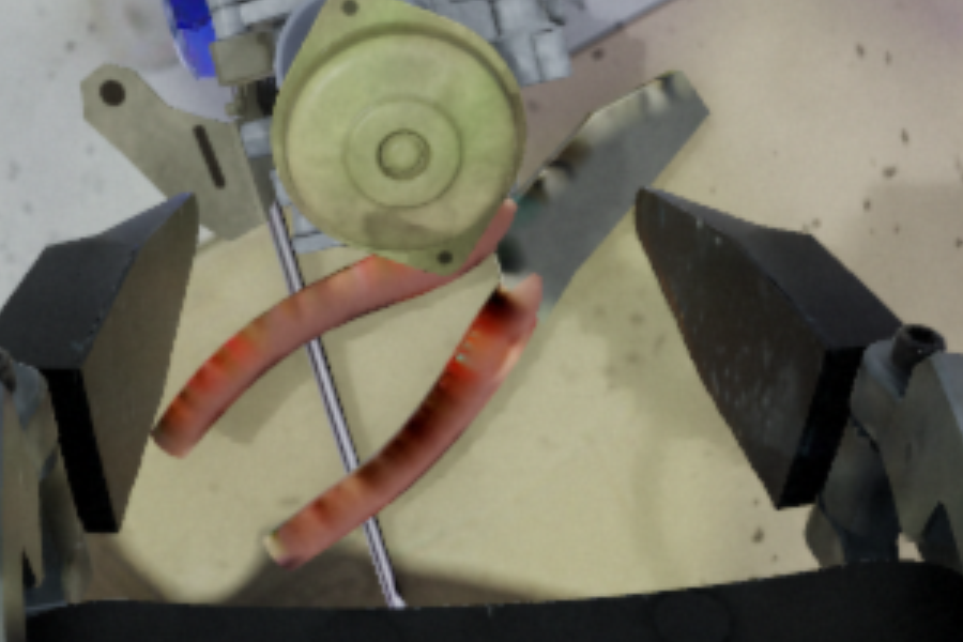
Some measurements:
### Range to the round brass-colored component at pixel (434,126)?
6.3 in

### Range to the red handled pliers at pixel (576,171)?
9.0 in

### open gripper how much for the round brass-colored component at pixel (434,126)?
2.0 in

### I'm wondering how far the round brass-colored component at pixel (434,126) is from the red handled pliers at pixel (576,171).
3.3 in

